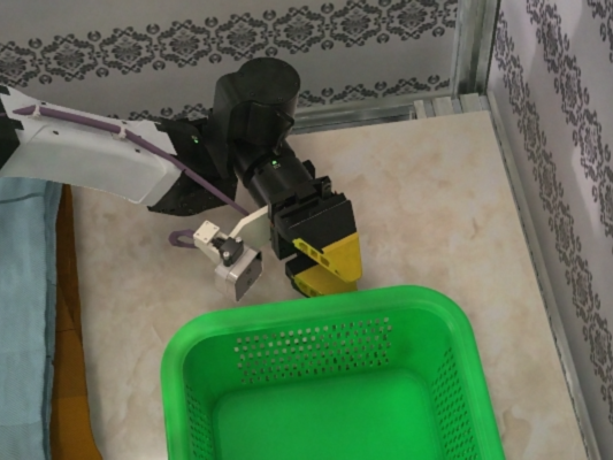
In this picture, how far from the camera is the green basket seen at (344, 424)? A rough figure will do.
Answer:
116 centimeters or so.
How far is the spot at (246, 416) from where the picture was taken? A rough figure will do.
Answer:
About 116 centimeters.
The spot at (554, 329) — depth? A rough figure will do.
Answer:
Maybe 122 centimeters.
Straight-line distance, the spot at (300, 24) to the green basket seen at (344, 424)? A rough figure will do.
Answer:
It comes to 43 centimeters.
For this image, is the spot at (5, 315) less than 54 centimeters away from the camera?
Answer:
No.
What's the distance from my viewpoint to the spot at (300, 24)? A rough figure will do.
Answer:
Depth: 133 centimeters.
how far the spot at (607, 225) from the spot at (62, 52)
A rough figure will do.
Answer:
About 59 centimeters apart.
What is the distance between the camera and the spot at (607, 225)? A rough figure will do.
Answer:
Roughly 106 centimeters from the viewpoint.
